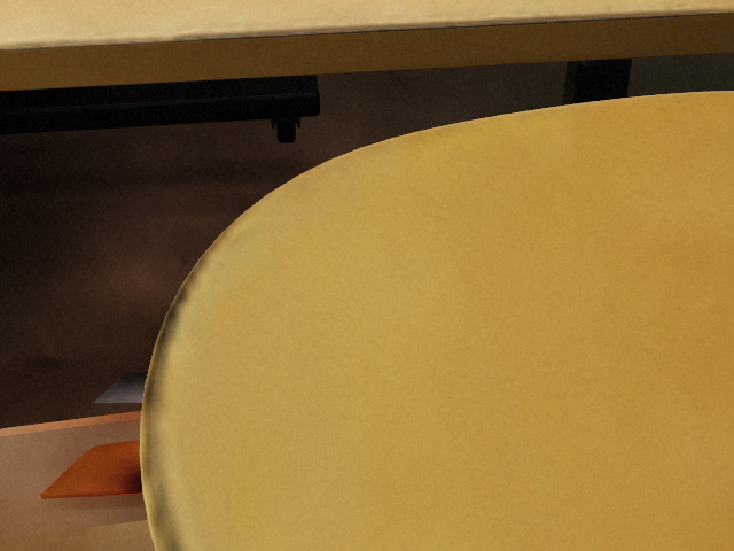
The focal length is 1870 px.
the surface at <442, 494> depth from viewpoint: 17.7 inches.
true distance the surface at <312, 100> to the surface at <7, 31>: 42.0 inches.
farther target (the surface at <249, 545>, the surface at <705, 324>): The surface at <705, 324>.
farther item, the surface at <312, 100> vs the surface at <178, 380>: The surface at <312, 100>.
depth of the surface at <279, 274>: 19.0 inches.
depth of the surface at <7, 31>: 26.0 inches.
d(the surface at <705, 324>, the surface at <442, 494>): 4.1 inches.
